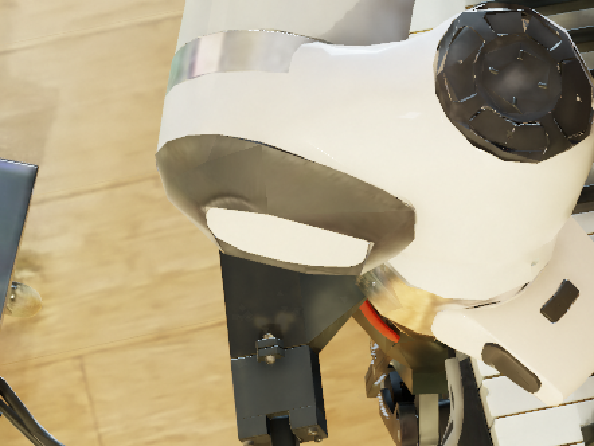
**Question:** If I'm looking through this camera, how far away is the point at (280, 300)? Use m. Return JSON.
**Answer:** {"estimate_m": 1.34}

**Question:** Does the point at (258, 97) lie farther from the camera than the point at (484, 390)? Return JSON.
**Answer:** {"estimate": false}

**Question:** For this image, determine the depth of the point at (269, 140). Use m. Return JSON.
**Answer:** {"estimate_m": 1.22}

**Question:** Is the point at (121, 11) more remote from the camera than the point at (553, 145)? Return JSON.
**Answer:** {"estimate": true}

